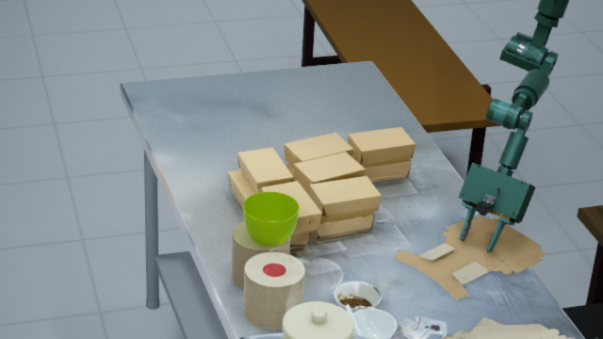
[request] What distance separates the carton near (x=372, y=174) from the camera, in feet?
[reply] 10.5 feet
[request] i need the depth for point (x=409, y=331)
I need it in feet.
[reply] 8.9 feet
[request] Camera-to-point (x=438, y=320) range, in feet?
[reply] 9.0 feet
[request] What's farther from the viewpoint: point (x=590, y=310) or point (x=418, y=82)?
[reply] Point (x=418, y=82)
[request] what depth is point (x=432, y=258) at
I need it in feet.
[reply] 9.6 feet
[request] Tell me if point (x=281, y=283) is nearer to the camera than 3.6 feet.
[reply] Nope
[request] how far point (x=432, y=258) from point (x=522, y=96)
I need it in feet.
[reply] 1.5 feet
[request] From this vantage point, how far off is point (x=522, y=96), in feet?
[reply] 9.9 feet
